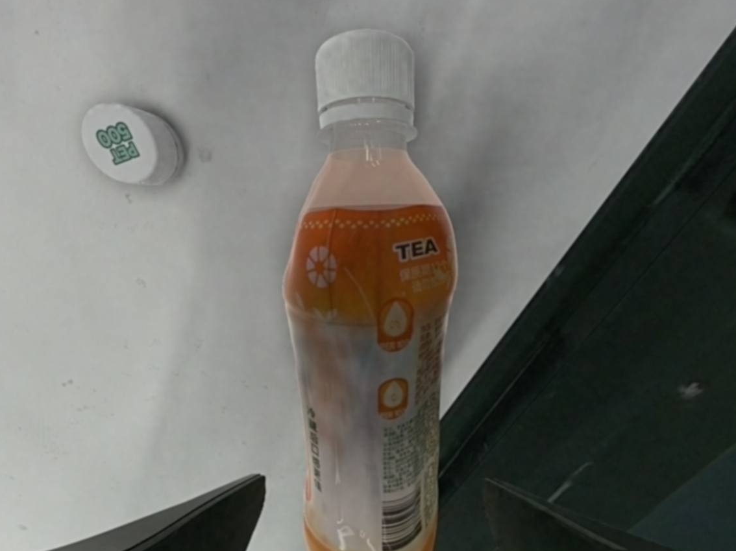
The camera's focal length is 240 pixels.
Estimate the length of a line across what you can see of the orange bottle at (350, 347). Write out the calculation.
Actual span ≈ 5.2 cm
Edges: (292, 342), (443, 355)
Span in the image = √((443 − 292)² + (355 − 342)²) = 152 px
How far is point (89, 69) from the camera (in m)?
0.10
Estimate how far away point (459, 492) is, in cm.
16.7
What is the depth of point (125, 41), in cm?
10.0
